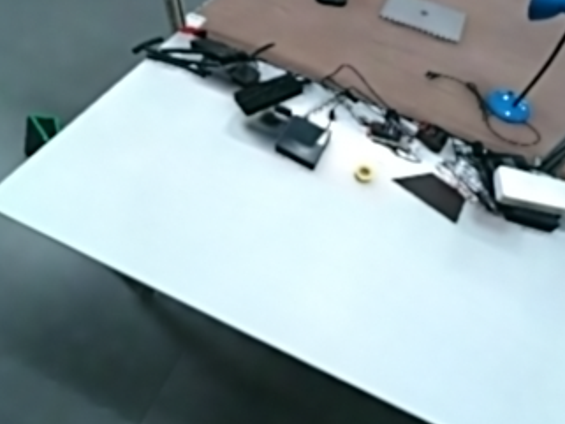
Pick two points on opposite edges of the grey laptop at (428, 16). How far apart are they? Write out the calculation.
Actual size ~ 30.7 cm
Edge pixels: (385, 3), (462, 28)
Size in the image = sqrt((462 - 385)**2 + (28 - 3)**2) = 81 px
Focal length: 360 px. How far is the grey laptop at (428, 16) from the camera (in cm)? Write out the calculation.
Distance from the camera = focal length * actual size / size in the image = 360 * 30.7 / 81 = 136.4 cm
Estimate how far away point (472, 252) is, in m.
0.868
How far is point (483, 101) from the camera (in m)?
1.154
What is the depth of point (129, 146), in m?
0.893
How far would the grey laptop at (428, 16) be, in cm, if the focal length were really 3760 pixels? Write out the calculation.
Distance from the camera = focal length * actual size / size in the image = 3760 * 30.7 / 81 = 1425.1 cm
